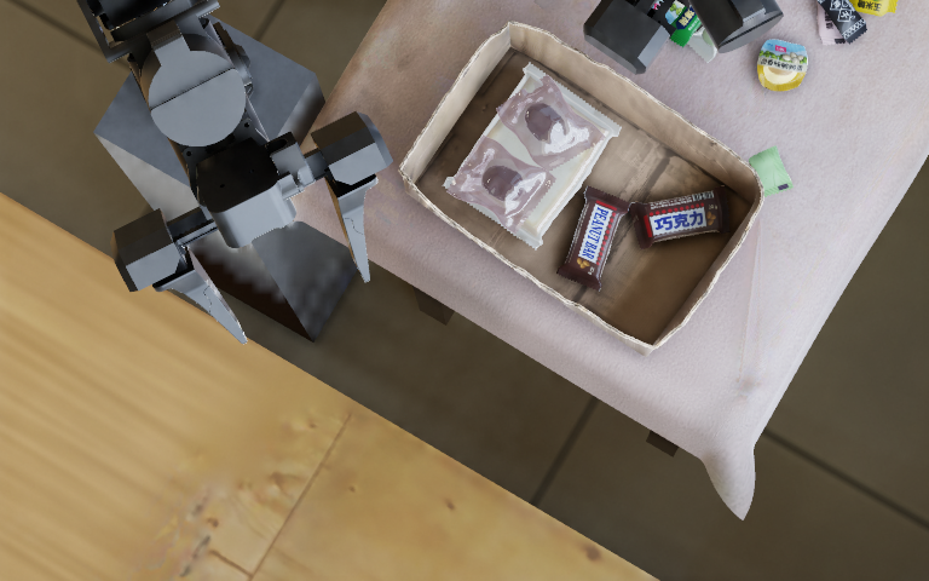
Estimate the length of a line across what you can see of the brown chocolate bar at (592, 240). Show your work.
Real size: about 8.0 cm
Opposite edges: (577, 283), (609, 193)
Size in the image = sqrt((609 - 577)^2 + (283 - 193)^2) = 96 px
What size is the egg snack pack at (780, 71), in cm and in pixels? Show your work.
Real size: about 4.3 cm
Opposite edges: (776, 91), (786, 42)
Size in the image = sqrt((786 - 776)^2 + (91 - 42)^2) = 50 px
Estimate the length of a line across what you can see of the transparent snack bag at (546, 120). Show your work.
Real size: about 7.4 cm
Opposite edges: (521, 90), (576, 157)
Size in the image = sqrt((576 - 521)^2 + (157 - 90)^2) = 87 px
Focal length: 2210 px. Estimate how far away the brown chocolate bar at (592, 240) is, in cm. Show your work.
Distance from the camera = focal length * real size / size in the image = 2210 * 8.0 / 96 = 184.2 cm
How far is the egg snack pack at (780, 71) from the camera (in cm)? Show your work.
Distance from the camera = focal length * real size / size in the image = 2210 * 4.3 / 50 = 190.1 cm
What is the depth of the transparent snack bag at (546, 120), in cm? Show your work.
Distance from the camera = focal length * real size / size in the image = 2210 * 7.4 / 87 = 188.0 cm
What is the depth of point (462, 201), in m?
1.869
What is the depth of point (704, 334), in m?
1.849
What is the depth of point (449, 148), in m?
1.878
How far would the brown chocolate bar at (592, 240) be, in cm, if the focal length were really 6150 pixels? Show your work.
Distance from the camera = focal length * real size / size in the image = 6150 * 8.0 / 96 = 512.5 cm
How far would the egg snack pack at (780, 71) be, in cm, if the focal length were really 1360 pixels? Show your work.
Distance from the camera = focal length * real size / size in the image = 1360 * 4.3 / 50 = 117.0 cm
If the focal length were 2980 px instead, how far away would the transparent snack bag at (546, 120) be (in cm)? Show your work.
Distance from the camera = focal length * real size / size in the image = 2980 * 7.4 / 87 = 253.5 cm
